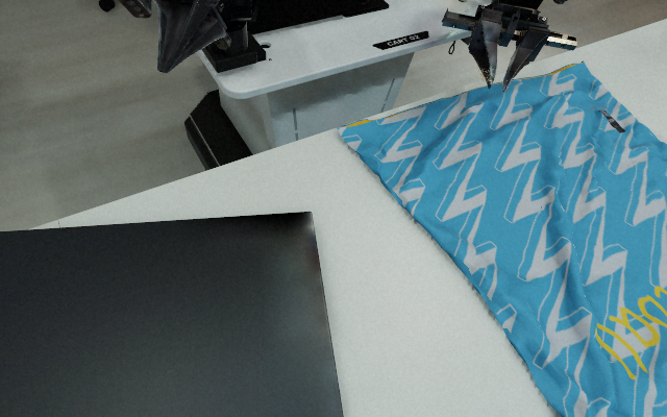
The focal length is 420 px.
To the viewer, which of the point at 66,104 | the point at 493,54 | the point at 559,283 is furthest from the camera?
the point at 66,104

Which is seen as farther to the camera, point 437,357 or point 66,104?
point 66,104

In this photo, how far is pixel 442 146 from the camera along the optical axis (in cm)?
58.9

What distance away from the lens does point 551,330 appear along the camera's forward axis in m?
0.448

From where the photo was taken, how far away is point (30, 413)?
1.078 ft

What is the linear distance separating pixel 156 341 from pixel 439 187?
37.9 cm

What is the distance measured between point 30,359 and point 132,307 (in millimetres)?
85

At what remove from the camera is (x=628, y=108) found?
71.6 centimetres

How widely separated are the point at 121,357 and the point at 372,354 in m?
0.229

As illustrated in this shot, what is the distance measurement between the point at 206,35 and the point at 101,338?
0.312 m

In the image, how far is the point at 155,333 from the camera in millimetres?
374

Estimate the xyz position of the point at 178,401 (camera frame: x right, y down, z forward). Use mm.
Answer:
(-128, 160, 345)

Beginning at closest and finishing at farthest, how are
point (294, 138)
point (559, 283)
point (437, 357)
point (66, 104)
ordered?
point (437, 357) → point (559, 283) → point (294, 138) → point (66, 104)

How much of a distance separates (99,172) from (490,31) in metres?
1.366

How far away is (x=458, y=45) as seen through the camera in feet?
7.206

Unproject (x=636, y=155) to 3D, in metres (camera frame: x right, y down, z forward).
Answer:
(0.459, -0.080, 0.633)

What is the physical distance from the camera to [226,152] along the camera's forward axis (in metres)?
1.373

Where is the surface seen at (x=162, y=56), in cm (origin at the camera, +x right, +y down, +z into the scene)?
(-17.5, -15.4, 42.5)

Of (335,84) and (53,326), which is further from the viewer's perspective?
(335,84)

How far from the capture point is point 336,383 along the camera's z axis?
0.368m

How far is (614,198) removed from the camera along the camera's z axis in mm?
578

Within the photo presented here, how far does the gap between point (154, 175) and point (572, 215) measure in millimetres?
1316
